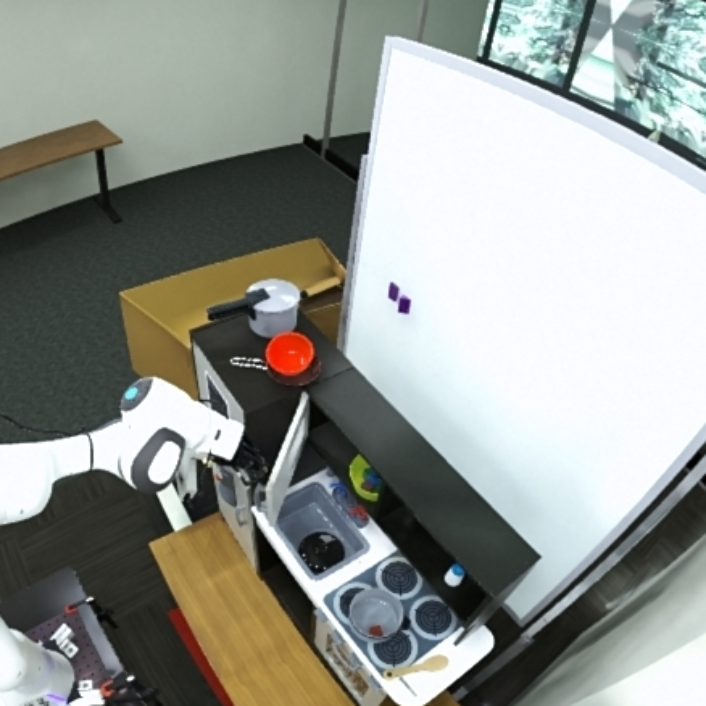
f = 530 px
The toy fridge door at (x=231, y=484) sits 1.414m from the camera.
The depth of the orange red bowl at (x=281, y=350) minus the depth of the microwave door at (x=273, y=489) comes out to 0.219m.
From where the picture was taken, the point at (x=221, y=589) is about 1.662m away.
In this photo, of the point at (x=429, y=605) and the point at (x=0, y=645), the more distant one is the point at (x=429, y=605).
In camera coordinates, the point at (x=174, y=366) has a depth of 1.760m.
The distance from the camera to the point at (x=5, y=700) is 0.845m.
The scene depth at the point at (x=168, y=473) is 0.803m.
